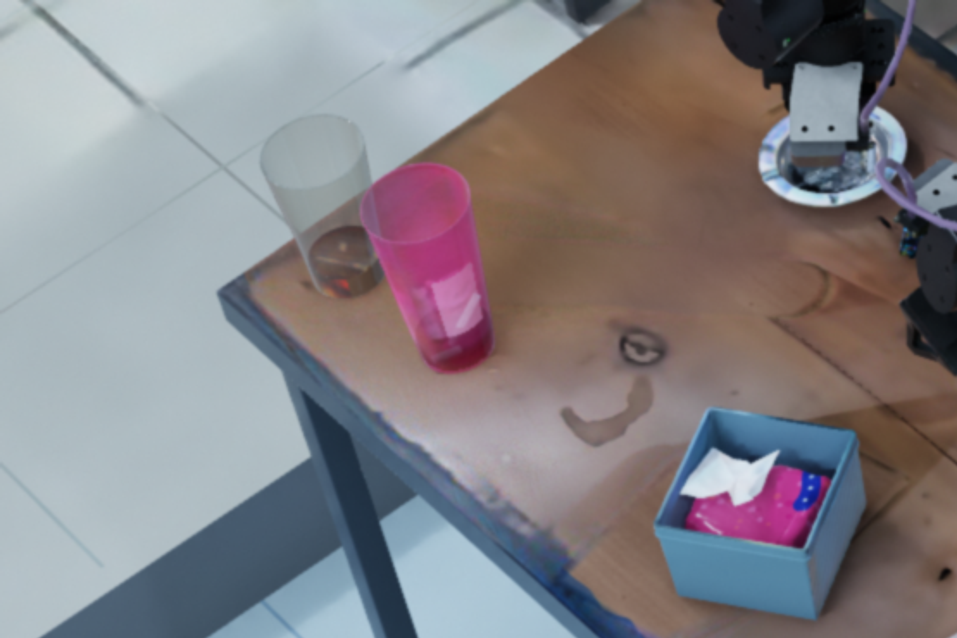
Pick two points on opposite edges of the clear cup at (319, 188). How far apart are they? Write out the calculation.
Actual size: about 15.0 cm
Edge pixels: (305, 117), (341, 299)
Apparent size = sqrt((341 - 305)^2 + (299 - 117)^2) = 186 px
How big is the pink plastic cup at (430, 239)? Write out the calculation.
Actual size: about 17.1 cm
Edge pixels: (399, 167), (483, 362)
Apparent size = sqrt((483 - 399)^2 + (362 - 167)^2) = 212 px
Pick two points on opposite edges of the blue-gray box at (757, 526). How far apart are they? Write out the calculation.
Actual size: about 14.1 cm
Edge pixels: (743, 606), (777, 417)
Apparent size = sqrt((777 - 743)^2 + (606 - 417)^2) = 192 px
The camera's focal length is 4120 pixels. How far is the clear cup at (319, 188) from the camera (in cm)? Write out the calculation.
Depth = focal length * actual size / apparent size = 4120 * 15.0 / 186 = 332.3 cm
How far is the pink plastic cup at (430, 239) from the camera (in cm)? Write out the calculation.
Depth = focal length * actual size / apparent size = 4120 * 17.1 / 212 = 332.3 cm
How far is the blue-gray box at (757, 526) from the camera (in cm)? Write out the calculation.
Depth = focal length * actual size / apparent size = 4120 * 14.1 / 192 = 302.6 cm
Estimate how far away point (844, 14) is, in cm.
312.1
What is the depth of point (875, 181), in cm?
325.2
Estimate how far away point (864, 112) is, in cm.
306.6
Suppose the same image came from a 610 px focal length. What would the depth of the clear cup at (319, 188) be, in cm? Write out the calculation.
Depth = focal length * actual size / apparent size = 610 * 15.0 / 186 = 49.2 cm
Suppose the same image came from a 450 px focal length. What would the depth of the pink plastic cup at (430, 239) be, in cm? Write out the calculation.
Depth = focal length * actual size / apparent size = 450 * 17.1 / 212 = 36.3 cm
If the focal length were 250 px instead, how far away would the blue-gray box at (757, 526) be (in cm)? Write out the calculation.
Depth = focal length * actual size / apparent size = 250 * 14.1 / 192 = 18.4 cm
